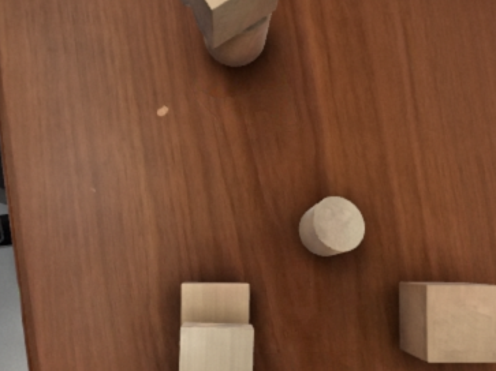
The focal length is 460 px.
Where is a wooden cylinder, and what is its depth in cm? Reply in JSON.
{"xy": [238, 52], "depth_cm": 19.9}
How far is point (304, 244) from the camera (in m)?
0.210
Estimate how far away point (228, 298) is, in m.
0.196
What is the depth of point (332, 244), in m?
0.183
